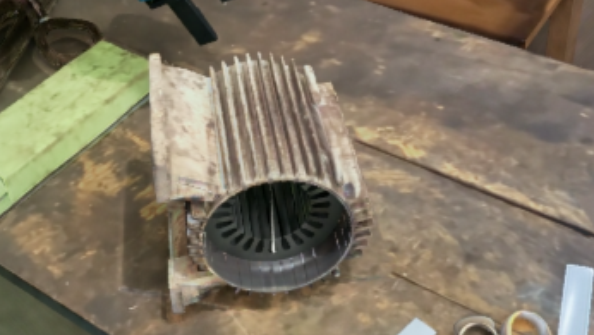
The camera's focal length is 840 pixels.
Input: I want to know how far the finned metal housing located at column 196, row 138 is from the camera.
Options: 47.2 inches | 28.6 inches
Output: 28.6 inches
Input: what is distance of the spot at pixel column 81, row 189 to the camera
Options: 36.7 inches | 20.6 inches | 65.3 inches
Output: 36.7 inches
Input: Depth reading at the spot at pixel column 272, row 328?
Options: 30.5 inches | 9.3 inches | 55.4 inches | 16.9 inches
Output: 30.5 inches
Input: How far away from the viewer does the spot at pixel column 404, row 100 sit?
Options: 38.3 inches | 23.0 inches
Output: 38.3 inches
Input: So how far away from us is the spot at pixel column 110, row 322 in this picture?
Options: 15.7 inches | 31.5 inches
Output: 31.5 inches
